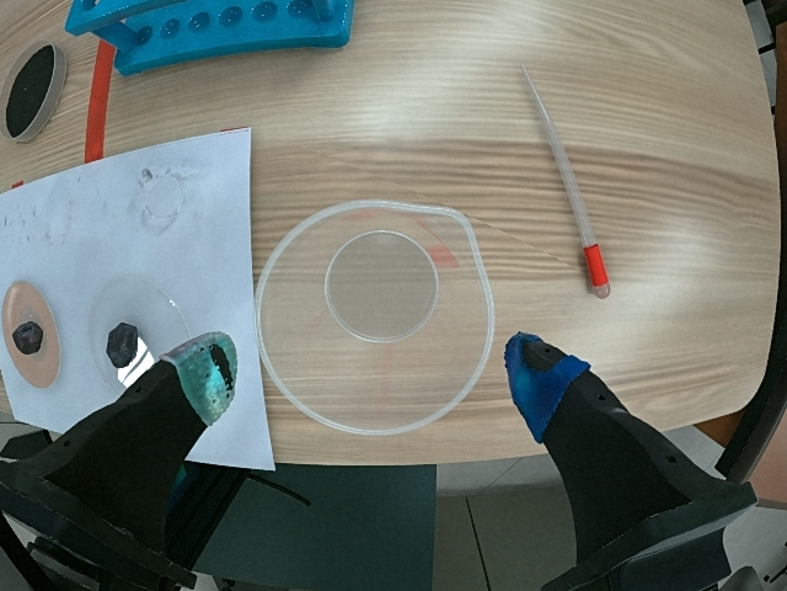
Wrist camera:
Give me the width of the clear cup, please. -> About 0.077 m.
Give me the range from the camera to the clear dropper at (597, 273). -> About 0.199 m.
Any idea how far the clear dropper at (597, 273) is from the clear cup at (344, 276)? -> About 0.143 m.
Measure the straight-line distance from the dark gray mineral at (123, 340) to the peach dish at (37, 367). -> About 0.141 m.
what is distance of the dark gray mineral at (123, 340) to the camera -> About 0.193 m.
